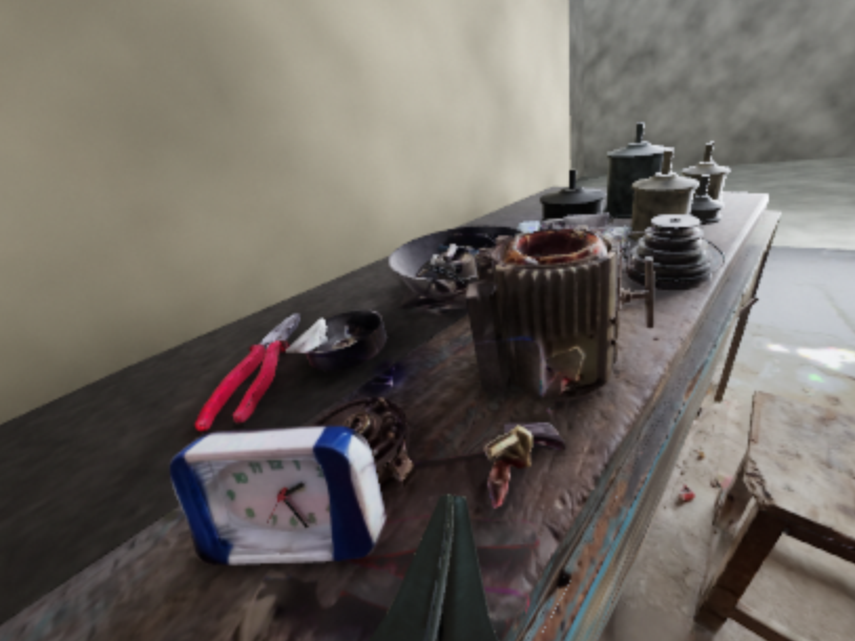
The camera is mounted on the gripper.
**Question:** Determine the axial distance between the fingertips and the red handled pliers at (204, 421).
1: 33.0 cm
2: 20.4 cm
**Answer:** 2

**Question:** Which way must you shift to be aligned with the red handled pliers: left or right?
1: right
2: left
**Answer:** 2

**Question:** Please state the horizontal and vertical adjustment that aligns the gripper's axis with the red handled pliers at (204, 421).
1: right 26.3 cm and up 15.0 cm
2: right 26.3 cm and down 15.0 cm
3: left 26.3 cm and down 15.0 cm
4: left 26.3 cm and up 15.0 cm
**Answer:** 3

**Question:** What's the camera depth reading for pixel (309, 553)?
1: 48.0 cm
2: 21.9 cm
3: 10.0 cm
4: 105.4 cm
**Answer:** 2

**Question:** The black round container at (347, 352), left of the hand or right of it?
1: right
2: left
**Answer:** 2

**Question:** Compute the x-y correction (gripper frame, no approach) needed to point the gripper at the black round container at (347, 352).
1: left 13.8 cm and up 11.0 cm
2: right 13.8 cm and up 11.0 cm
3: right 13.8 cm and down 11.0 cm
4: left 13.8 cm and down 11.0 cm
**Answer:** 4

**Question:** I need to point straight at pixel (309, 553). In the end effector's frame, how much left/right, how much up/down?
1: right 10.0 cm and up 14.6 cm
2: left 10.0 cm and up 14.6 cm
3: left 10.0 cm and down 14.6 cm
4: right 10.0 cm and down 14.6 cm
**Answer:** 3

